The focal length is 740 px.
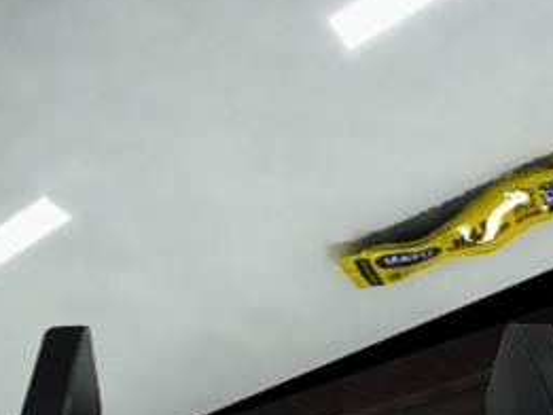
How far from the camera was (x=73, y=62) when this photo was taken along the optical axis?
0.233m

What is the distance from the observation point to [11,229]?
28.3 centimetres

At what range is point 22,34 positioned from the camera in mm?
224

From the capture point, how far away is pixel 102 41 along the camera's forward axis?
22.8 centimetres

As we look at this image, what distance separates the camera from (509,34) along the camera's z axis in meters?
0.241

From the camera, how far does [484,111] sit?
26.2 centimetres

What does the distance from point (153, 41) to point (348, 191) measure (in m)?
0.097

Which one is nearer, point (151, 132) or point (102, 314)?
point (151, 132)

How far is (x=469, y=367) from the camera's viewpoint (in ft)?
1.514

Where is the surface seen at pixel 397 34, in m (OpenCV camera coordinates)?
(0.038, -0.055, 0.237)

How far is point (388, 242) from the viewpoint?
30.6 centimetres

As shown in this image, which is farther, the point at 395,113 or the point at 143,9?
the point at 395,113

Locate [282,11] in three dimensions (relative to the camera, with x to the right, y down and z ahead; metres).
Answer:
(0.002, -0.060, 0.227)

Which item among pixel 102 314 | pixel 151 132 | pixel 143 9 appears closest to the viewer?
pixel 143 9

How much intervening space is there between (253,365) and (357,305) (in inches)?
2.52

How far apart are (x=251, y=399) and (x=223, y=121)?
1.061 feet

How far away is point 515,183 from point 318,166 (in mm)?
74
